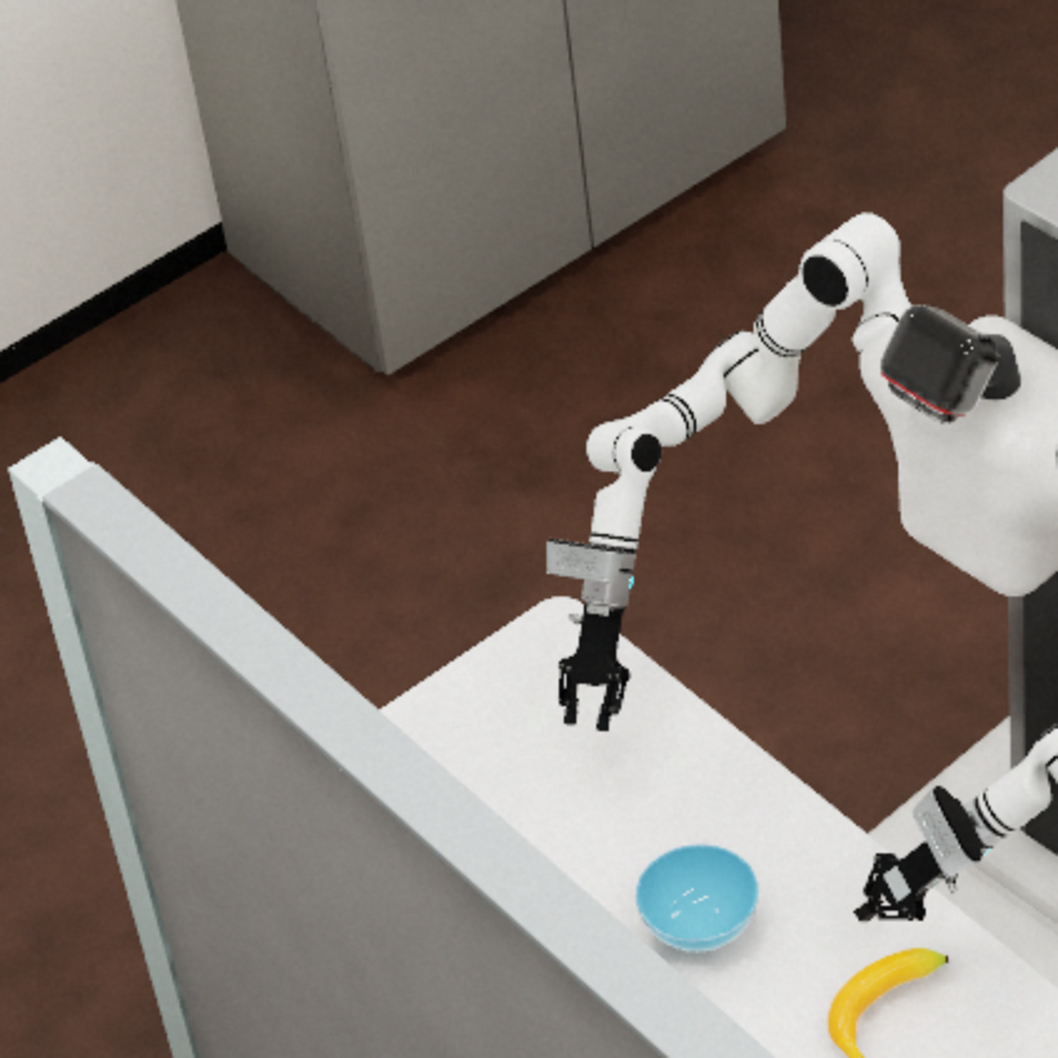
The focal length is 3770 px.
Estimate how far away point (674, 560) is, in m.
6.004
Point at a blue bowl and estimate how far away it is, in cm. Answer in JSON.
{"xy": [674, 892], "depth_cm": 455.0}
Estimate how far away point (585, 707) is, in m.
4.792
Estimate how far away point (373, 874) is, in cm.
398.2
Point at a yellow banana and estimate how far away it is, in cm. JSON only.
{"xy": [842, 1011], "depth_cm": 438.7}
